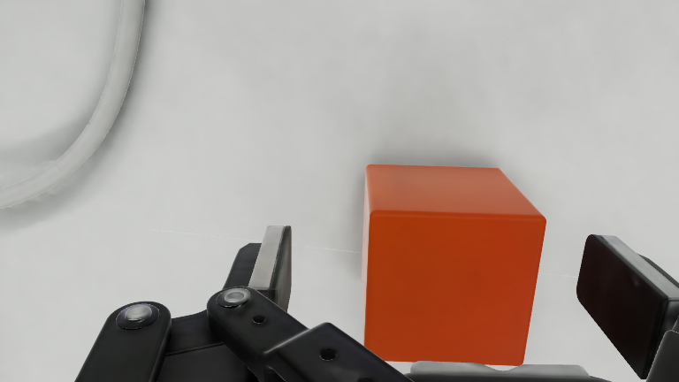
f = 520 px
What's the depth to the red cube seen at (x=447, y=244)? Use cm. 14.7 centimeters
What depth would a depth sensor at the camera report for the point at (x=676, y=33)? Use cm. 17.4 centimeters
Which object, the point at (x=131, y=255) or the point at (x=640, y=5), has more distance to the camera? The point at (x=131, y=255)
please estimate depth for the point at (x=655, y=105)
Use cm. 18.2 centimeters
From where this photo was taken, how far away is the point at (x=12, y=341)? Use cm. 22.2 centimeters
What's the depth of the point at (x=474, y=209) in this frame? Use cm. 14.8 centimeters
